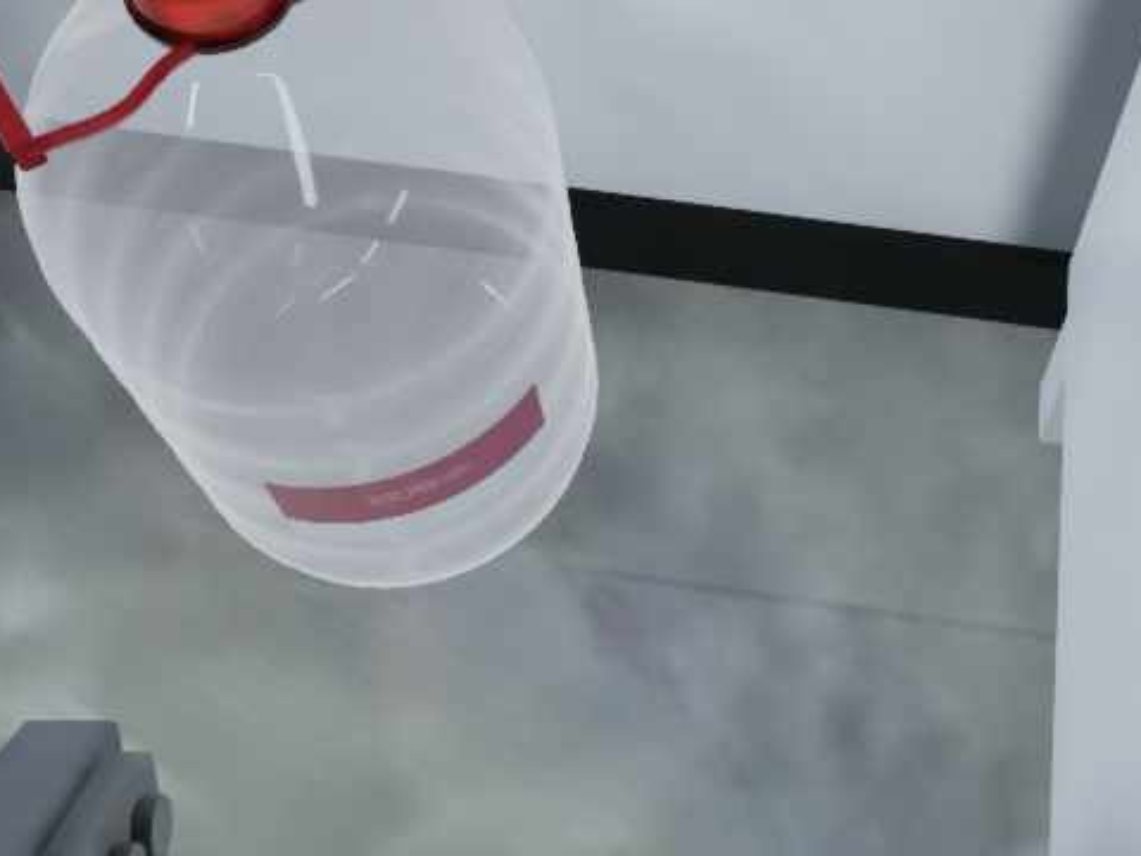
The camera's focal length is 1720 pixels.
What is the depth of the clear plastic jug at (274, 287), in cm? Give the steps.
True span ≈ 25.6 cm
Endpoints: (76, 322), (574, 236)
Span in the image = √((574 − 76)² + (322 − 236)²) = 505 px
Depth = focal length × true span / span in the image = 1720 × 25.6 / 505 = 87.2 cm
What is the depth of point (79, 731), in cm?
8.6
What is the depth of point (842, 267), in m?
1.185
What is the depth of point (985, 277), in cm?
116.8
